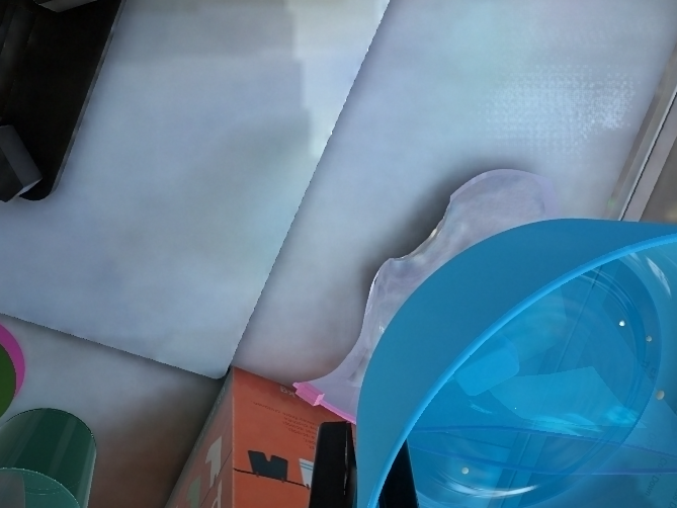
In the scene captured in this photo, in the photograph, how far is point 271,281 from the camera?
1.331 ft

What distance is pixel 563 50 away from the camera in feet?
1.313

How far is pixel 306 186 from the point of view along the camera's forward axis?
0.386m

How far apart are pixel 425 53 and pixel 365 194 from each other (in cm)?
9.9

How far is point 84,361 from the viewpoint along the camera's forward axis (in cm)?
39.6

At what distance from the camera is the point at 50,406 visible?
0.400 m

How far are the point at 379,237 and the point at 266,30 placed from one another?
0.497ft

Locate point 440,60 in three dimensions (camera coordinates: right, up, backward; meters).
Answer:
(0.067, 0.126, -0.387)

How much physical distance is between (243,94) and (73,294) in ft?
0.534

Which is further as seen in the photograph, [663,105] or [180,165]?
[663,105]

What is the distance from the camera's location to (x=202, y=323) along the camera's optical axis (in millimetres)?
398

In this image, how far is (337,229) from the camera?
404 millimetres

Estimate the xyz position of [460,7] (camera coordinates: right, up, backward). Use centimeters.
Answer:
(7.9, 15.8, -38.0)

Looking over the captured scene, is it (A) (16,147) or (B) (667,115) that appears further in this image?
(B) (667,115)

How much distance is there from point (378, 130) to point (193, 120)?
11.8 cm

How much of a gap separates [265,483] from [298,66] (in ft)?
0.779

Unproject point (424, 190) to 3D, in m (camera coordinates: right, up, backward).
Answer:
(0.059, 0.043, -0.409)

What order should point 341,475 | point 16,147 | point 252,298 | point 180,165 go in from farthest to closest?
1. point 252,298
2. point 180,165
3. point 16,147
4. point 341,475

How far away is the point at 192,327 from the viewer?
1.303 ft

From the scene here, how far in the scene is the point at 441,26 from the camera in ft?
1.250

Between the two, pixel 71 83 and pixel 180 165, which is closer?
pixel 71 83

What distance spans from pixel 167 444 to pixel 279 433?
0.359 feet

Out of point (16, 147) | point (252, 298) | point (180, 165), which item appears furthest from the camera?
point (252, 298)
